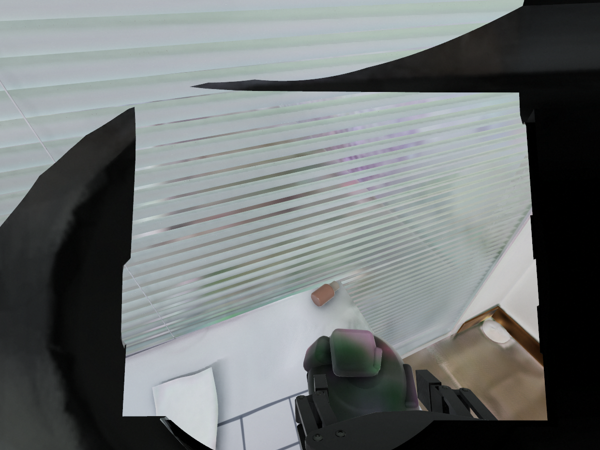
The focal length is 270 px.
- farther of pixel (106, 157) and pixel (532, 338): pixel (532, 338)
- the small reddish-brown bottle at pixel (322, 291) → pixel (106, 157) length: 0.494 m
- pixel (224, 335) depth beyond pixel (430, 410): 0.300 m
- the white oval disc at pixel (487, 326) camera distance: 1.232 m
